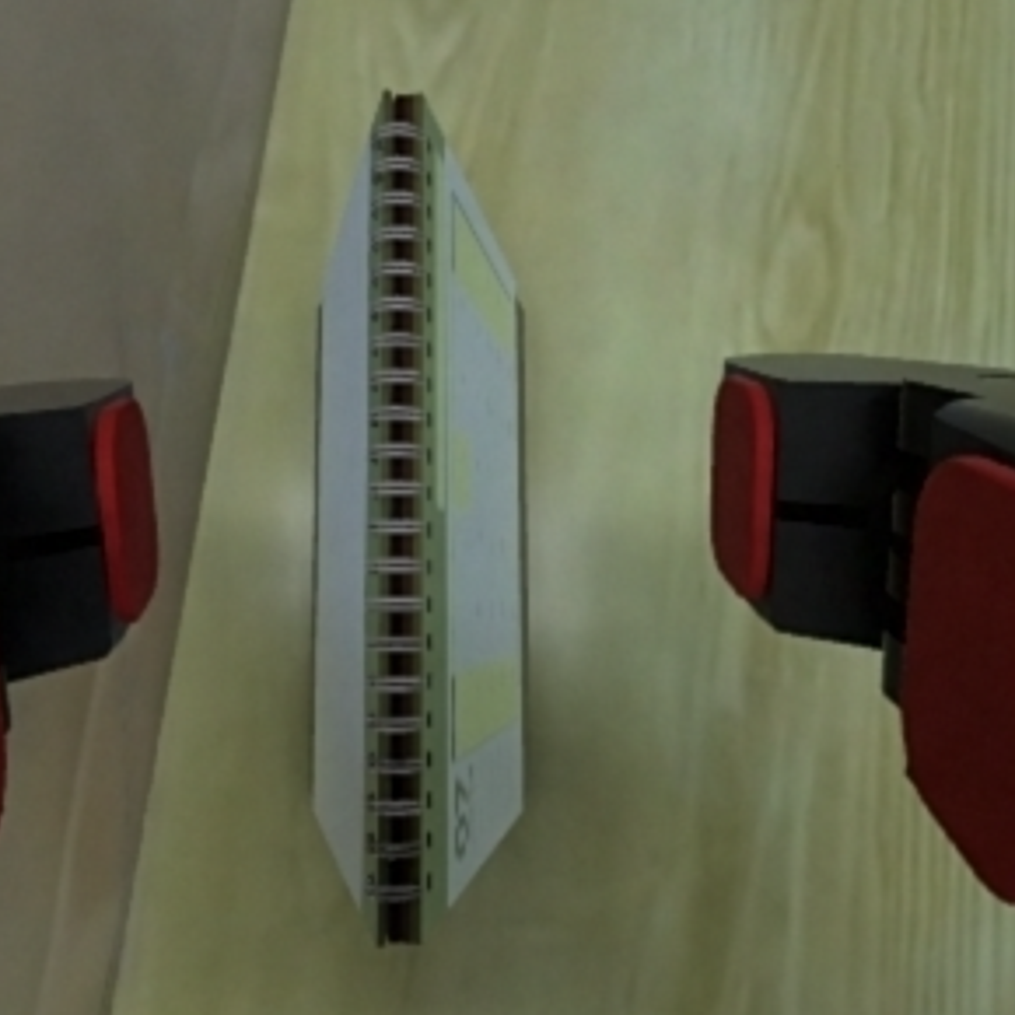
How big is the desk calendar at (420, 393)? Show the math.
Physical size ≈ 19.0 cm
Edges: (420, 95), (420, 944)
Size in the image = 944 - 95 = 849 px
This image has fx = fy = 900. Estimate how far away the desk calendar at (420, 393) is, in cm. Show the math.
Depth = focal length × physical size / size in the image = 900 × 19.0 / 849 = 20.1 cm
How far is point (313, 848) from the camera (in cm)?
34.6
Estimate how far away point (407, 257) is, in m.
0.21
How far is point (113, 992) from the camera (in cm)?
34.1
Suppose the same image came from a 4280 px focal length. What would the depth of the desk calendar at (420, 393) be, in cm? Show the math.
Depth = focal length × physical size / size in the image = 4280 × 19.0 / 849 = 95.8 cm
